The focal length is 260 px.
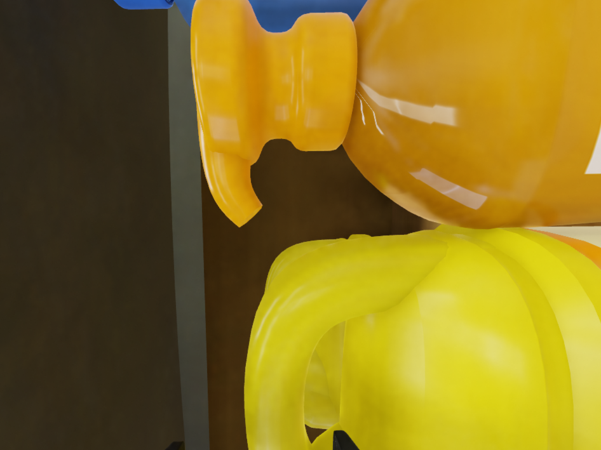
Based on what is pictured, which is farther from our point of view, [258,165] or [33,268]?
[258,165]

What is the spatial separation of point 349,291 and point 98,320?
0.19 metres

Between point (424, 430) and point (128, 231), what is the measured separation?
23.4 centimetres

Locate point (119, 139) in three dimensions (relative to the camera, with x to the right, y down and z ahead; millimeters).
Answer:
(-147, -67, 200)

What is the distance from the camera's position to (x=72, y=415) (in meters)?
0.15

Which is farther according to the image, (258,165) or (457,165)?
(258,165)

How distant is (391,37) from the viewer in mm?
68

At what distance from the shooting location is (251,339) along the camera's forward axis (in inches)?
3.04

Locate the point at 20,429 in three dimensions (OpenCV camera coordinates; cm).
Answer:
(-13.9, 10.0, 11.4)

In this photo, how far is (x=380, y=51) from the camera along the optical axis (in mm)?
69

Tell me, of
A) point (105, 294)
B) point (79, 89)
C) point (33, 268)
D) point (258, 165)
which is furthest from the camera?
point (258, 165)

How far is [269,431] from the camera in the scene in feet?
0.25

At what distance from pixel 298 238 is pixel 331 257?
0.37 m

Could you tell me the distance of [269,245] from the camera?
17.27 inches

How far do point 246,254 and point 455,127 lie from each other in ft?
1.31

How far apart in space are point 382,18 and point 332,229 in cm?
38.5

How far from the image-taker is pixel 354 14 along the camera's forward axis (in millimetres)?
124

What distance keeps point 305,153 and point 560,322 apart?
40.1 centimetres

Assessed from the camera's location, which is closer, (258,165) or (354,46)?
(354,46)

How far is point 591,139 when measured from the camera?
0.215 ft

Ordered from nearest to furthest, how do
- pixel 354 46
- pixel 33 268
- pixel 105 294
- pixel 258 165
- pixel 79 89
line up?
pixel 354 46 < pixel 33 268 < pixel 79 89 < pixel 105 294 < pixel 258 165

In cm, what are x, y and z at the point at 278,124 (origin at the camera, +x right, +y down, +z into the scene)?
(-0.7, -2.9, 7.7)

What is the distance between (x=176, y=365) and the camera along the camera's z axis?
308 millimetres
